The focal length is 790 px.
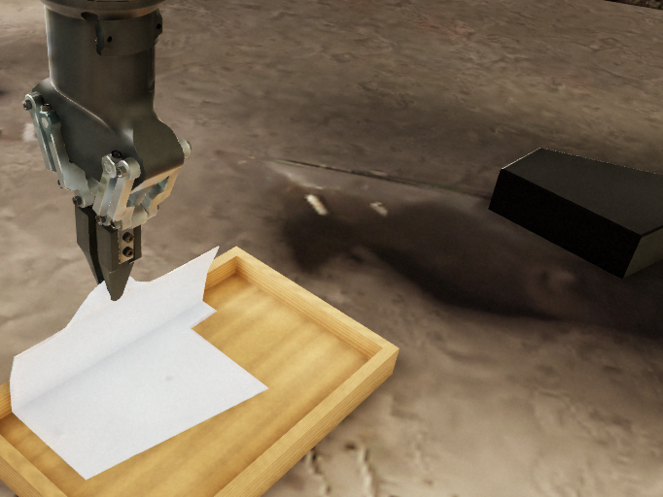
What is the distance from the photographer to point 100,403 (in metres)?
0.473

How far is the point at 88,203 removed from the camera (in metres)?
0.420

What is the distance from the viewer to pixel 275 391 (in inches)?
19.85

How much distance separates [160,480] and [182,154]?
0.615ft

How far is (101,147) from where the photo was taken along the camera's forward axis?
0.381 m

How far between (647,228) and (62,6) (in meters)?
0.511

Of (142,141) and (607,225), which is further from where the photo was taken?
(607,225)

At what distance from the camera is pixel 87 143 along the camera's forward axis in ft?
1.275

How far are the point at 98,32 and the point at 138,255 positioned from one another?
5.49 inches

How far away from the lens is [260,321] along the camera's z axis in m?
0.554

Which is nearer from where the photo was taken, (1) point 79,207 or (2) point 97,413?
(1) point 79,207

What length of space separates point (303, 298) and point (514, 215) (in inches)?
10.16

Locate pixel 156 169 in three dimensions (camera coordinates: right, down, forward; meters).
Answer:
(-0.083, -0.037, 0.368)

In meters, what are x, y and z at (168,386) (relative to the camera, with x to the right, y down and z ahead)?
(-0.103, 0.087, 0.492)

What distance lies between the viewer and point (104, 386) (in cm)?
48.4

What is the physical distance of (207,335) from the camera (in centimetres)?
53.6

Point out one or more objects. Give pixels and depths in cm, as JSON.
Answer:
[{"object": "white sheet", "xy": [93, 392], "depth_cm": 47.9}]

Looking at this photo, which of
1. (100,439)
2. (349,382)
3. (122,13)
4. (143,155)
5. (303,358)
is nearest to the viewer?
(122,13)
